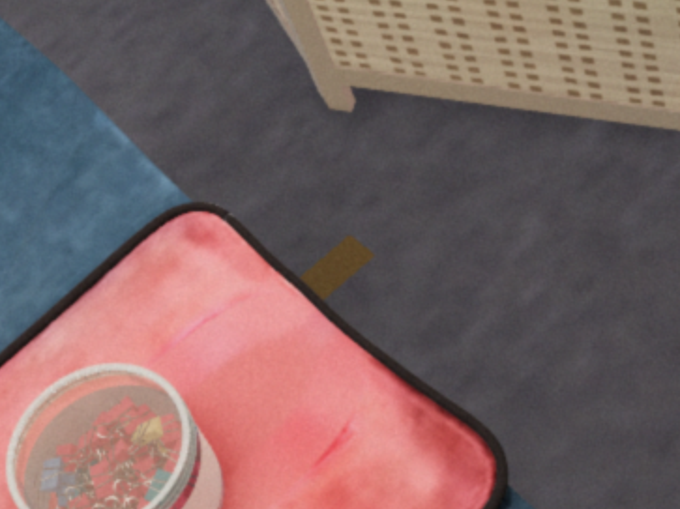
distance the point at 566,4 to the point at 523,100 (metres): 0.177
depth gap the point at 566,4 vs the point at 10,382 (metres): 0.749
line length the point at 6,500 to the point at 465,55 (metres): 1.042
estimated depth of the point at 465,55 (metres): 1.983
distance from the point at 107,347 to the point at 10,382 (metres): 0.064
